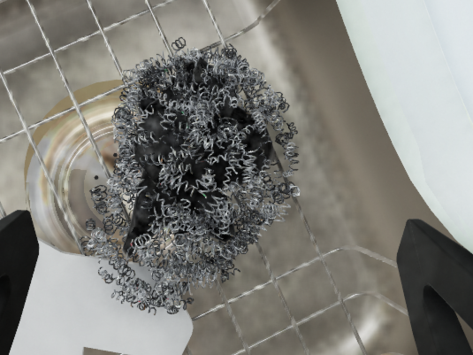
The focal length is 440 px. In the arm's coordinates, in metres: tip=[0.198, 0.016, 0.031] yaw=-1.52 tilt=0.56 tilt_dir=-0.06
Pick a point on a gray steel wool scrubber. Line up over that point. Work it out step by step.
Gray steel wool scrubber: at (179, 158)
Where the gripper would land: (209, 192)
Error right in the picture ~ -0.011 m
Error up in the picture ~ 0.014 m
Picture right, in the arm's axes = (cos(yaw), sin(yaw)) = (cos(-1.52), sin(-1.52)) = (0.051, -0.999)
Picture up, in the arm's axes = (-sin(yaw), cos(yaw)) = (0.999, 0.051)
Move = error right * picture right + error up * picture up = -0.011 * (0.051, -0.999) + 0.014 * (0.999, 0.051) = (0.013, 0.012) m
New position = tip + move = (0.198, 0.016) + (0.013, 0.012) = (0.211, 0.028) m
Distance to move = sqrt(0.013**2 + 0.012**2) = 0.018 m
Lined up before the move (within 0.02 m)? 0.018 < 0.02, so yes
